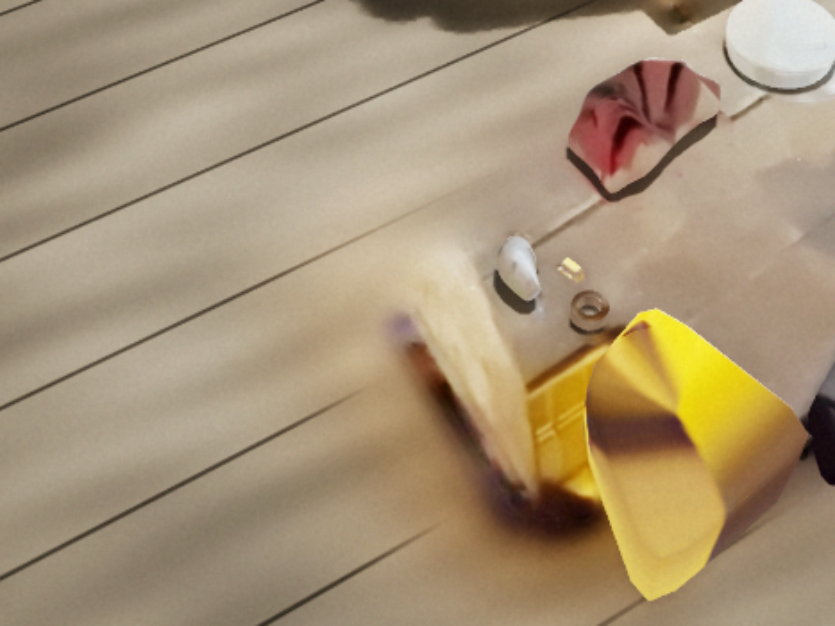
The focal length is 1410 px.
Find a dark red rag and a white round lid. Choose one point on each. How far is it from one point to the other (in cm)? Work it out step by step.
Dark red rag: at (660, 111), depth: about 180.6 cm
White round lid: at (791, 56), depth: about 189.4 cm
Gap across the image: about 20.2 cm
Depth gap = 189.4 - 180.6 = 8.8 cm
Total distance = sqrt(gap across the image^2 + depth gap^2) = sqrt(20.2^2 + 8.8^2) = 22.0 cm
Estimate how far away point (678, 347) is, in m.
1.532
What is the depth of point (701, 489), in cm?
144.0
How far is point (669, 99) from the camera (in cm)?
181.1
